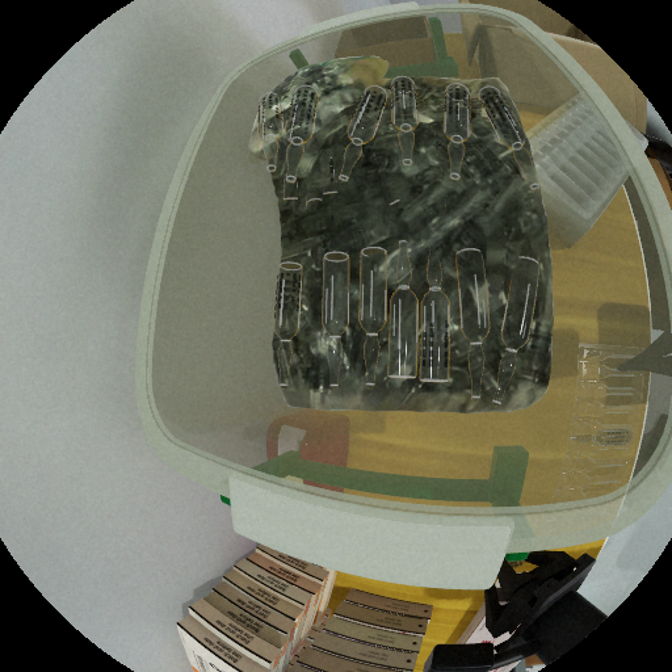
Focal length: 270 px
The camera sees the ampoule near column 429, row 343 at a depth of 5.4 in.
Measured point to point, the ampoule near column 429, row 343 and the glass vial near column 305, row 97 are 6.4 in apart.
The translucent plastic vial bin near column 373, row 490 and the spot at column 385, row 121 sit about 7.7 in from each other.
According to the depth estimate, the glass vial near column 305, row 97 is 4.6 in from the camera.
